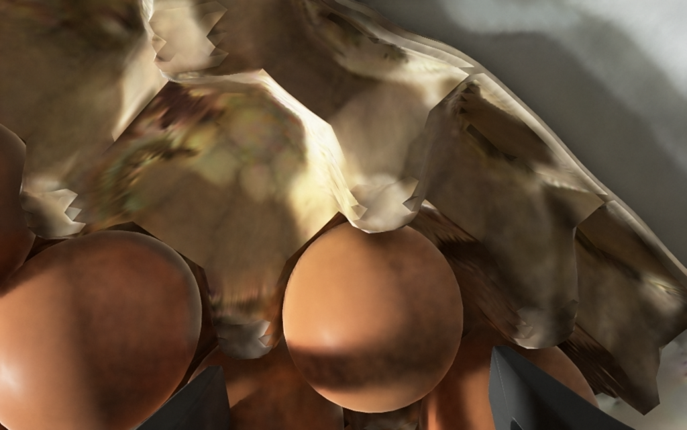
Question: Which one is less deep in the scene, the brown egg near (388, 303) or the surface at (146, 209)?
Answer: The brown egg near (388, 303).

Question: Estimate the camera's range to the surface at (84, 69).
Answer: Around 130mm.

Question: What's the camera's distance to the surface at (469, 315)?
Answer: Around 139mm.

Question: Quick one: how much further out is the surface at (239, 120) than the surface at (448, 322)?
Answer: Around 40mm.

Question: Need depth of the surface at (109, 312) from the camera.
Answer: Around 106mm.

